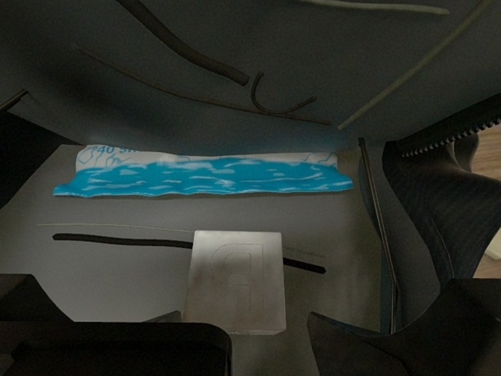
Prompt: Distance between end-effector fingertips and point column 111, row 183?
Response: 14.0 cm

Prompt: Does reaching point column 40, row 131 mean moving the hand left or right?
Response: Left

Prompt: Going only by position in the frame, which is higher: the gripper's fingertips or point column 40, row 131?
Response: Point column 40, row 131

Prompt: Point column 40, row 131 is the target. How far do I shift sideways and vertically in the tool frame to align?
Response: Left by 18.2 cm; up by 8.5 cm

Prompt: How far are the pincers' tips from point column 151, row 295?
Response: 6.9 cm

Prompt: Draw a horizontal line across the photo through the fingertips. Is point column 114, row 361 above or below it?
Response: Below

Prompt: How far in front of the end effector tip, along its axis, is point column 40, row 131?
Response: 12.2 cm

